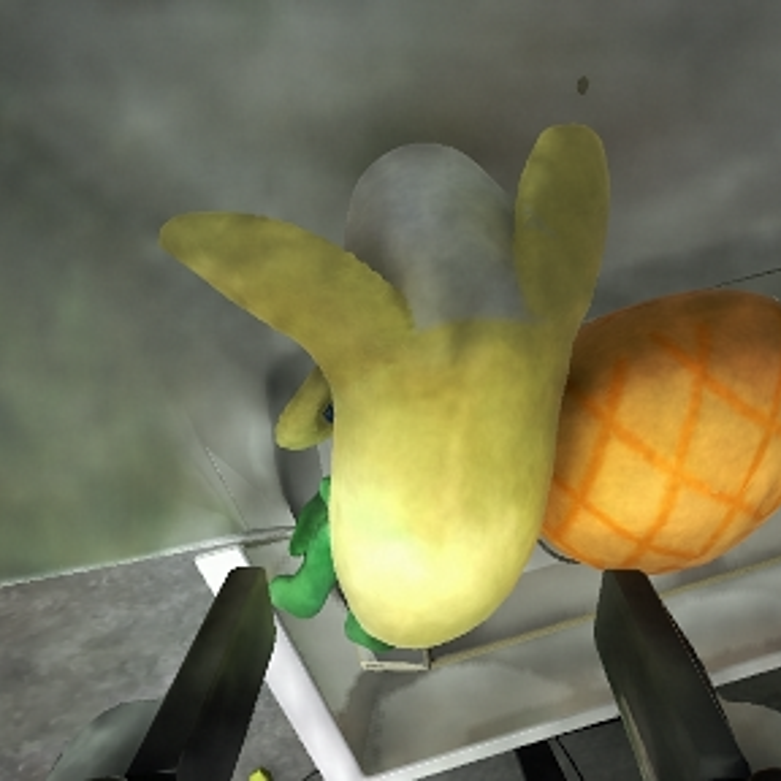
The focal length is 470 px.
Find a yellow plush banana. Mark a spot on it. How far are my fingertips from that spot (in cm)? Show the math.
Where the fingertips would meet: pixel (436, 578), depth ≈ 10.5 cm
Yellow plush banana: pixel (435, 386), depth ≈ 8.9 cm
Forward = object depth − fingertip depth = 8.9 − 10.5 = -1.6 cm
Right of the fingertips ≈ -0.1 cm
Down from the fingertips ≈ -4.3 cm
Straight-line distance = √(forward² + right² + down²) = √((-1.6)² + (-0.1)² + (-4.3)²) = 4.6 cm
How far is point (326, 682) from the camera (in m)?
0.157
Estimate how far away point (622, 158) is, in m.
0.162
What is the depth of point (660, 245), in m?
0.242
